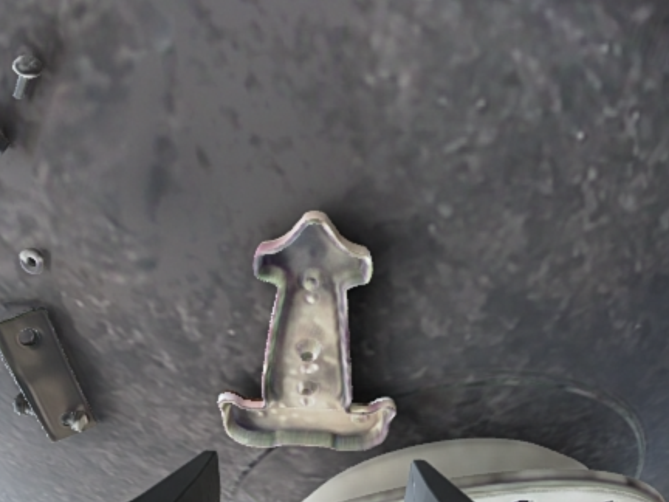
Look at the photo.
How far does the flat metal plate at <42, 361> lie from the point of view of this shot? Use a full sentence.
Looking through the camera, the flat metal plate at <42, 361> is about 156 millimetres away.
How much is the distance from the flat metal plate at <42, 361> to the point at <535, 182>? Use a full sentence.
A straight line from the flat metal plate at <42, 361> to the point at <535, 182> would be 170 millimetres long.
In this picture, how far from the camera is the metal bracket at <313, 245>? Tell me briefly.
The depth of the metal bracket at <313, 245> is 137 millimetres.
In terms of depth, which comes first from the camera: the point at <30, 178> or the point at <502, 380>? Use a full sentence.
Looking at the point at <30, 178> and the point at <502, 380>, what sits nearer the lens is the point at <30, 178>.
Depth to the point at <197, 254>, please. Use a full sentence.
In camera coordinates, the point at <197, 254> has a depth of 142 millimetres.
distance camera the point at <535, 182>
Use a full sentence.
The point at <535, 182> lies at roughly 131 millimetres from the camera.
Quick one: depth of the point at <116, 244>? Use a full sentence.
The point at <116, 244> lies at roughly 140 millimetres from the camera.
Looking at this photo, what's the depth of the point at <593, 157>? Use a full sentence.
The estimated depth of the point at <593, 157> from the camera is 126 millimetres.
